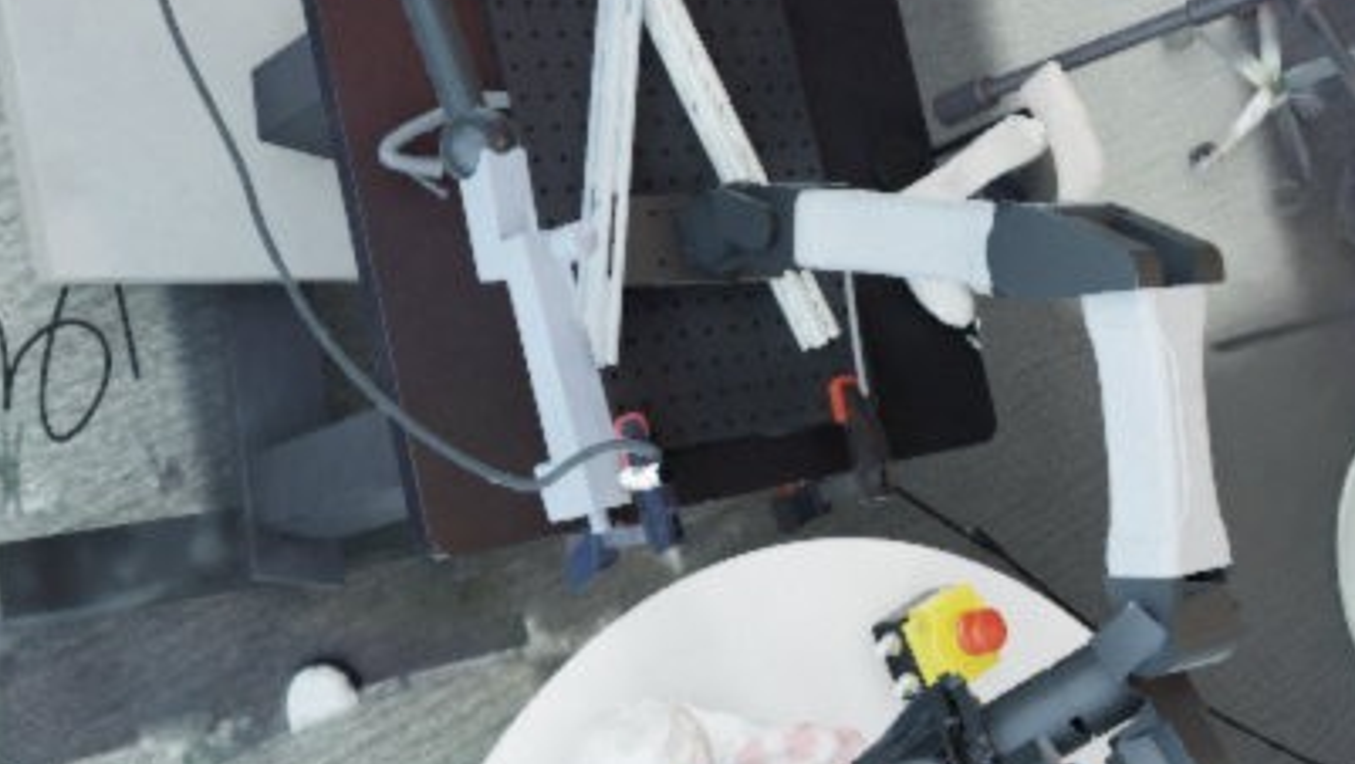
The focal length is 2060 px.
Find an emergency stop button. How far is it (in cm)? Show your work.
Location: (910, 640)
Edge pixels: (885, 665), (1000, 613)
Size in the image = √((1000 - 885)² + (665 - 613)²) = 126 px
Actual size ≈ 10.6 cm
Distance = focal length · actual size / size in the image = 2060 · 10.6 / 126 = 173.3 cm
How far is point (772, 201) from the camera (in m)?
1.52
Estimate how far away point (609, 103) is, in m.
1.60
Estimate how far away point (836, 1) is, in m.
1.83
